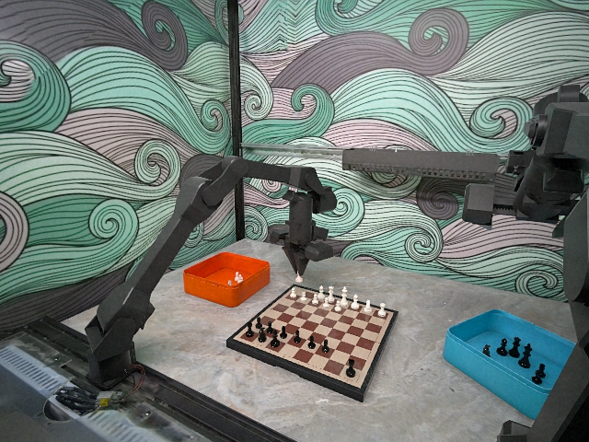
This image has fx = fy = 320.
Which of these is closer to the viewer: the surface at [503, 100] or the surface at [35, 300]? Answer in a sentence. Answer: That would be the surface at [35, 300].
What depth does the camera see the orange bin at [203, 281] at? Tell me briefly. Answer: Depth: 82.0 cm.
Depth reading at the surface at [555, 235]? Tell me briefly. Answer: 50.7 cm, roughly.
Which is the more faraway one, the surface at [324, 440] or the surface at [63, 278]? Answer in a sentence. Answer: The surface at [63, 278] is deeper.
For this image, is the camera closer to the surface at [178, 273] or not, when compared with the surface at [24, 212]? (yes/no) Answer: no
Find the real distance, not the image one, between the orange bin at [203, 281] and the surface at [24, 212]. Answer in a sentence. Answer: It's about 41.4 cm.
